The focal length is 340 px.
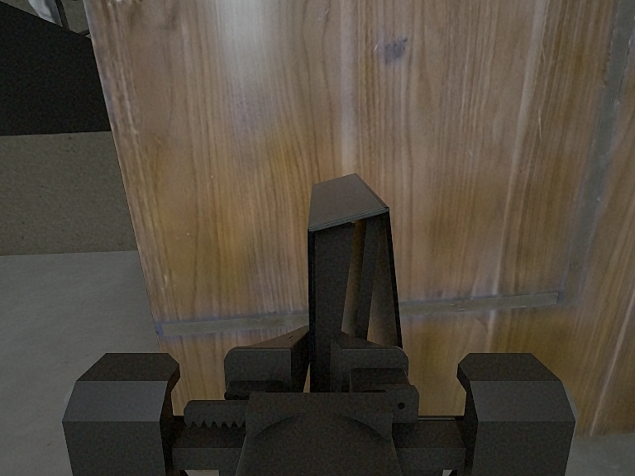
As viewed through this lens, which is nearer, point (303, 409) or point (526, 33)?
point (303, 409)

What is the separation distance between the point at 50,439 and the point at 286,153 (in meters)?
0.56

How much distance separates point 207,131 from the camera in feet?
1.05

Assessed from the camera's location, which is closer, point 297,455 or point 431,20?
point 297,455

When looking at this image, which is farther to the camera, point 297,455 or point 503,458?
point 503,458

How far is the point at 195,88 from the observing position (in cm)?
30.8

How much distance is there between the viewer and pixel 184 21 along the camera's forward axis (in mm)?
291

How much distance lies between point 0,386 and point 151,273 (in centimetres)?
51.9

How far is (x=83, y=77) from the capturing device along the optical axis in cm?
51.3

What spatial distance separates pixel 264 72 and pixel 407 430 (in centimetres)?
29.6

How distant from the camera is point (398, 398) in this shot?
12.9cm

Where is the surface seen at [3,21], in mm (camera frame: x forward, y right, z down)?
(376, -346, -239)

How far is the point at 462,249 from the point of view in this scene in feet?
1.23

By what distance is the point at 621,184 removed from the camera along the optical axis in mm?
364

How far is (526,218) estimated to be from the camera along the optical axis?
36.9cm

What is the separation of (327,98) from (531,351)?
15.39 inches

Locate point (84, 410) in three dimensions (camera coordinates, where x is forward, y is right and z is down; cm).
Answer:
(11.8, -8.1, 6.0)
